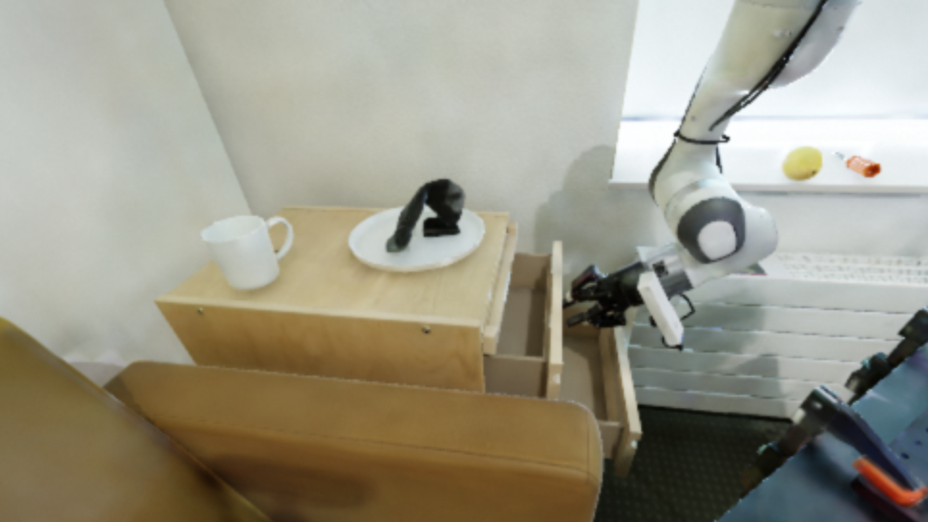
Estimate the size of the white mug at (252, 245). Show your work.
Real size ~ 12.4 cm
Edge pixels: (237, 216), (271, 282)
Apparent size = sqrt((271 - 237)**2 + (282 - 216)**2) = 74 px
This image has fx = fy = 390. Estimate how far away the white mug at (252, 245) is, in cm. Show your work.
Distance from the camera = focal length * real size / apparent size = 390 * 12.4 / 74 = 65.4 cm
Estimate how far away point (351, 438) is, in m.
0.467
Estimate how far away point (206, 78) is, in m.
0.899
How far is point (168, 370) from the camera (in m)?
0.578
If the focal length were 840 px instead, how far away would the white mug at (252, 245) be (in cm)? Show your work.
Distance from the camera = focal length * real size / apparent size = 840 * 12.4 / 74 = 140.8 cm
